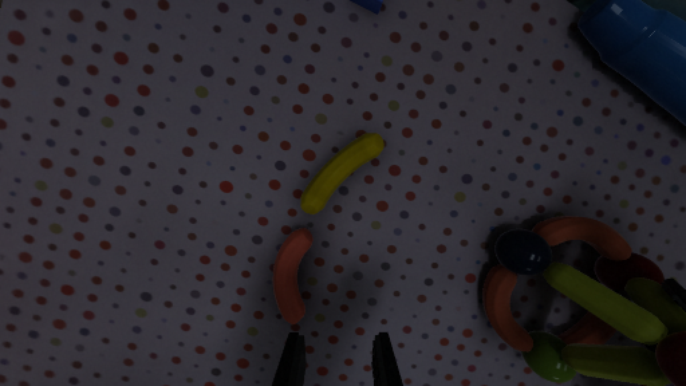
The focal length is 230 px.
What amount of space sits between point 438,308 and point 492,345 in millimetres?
62

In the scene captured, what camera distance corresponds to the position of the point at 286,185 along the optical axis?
180 mm

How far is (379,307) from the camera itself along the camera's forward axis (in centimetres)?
19.5

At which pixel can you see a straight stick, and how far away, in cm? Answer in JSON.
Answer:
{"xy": [643, 320], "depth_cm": 12.5}

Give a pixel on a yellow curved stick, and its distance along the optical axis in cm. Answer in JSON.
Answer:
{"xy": [369, 145], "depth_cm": 15.5}

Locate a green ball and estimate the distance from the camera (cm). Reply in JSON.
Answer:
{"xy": [555, 365], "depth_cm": 17.2}

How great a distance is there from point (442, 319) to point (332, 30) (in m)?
0.253

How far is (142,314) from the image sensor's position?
0.187 m

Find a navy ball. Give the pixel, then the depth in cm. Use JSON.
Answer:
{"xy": [524, 258], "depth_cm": 16.2}

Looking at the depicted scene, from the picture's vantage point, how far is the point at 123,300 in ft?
0.606

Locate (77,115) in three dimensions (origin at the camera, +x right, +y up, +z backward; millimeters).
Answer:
(-196, 57, -168)

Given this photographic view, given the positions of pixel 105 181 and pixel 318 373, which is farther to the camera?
pixel 318 373

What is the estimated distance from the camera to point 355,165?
0.165 metres

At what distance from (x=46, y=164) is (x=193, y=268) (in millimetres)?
132

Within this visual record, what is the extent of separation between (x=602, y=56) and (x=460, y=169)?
133mm

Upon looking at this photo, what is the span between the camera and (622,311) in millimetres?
131

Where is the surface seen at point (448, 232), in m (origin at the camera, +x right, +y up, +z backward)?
(0.088, -0.033, -0.191)

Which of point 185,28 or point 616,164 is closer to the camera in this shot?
point 185,28

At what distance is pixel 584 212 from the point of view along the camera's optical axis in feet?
0.637

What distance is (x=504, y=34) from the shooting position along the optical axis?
0.175 m
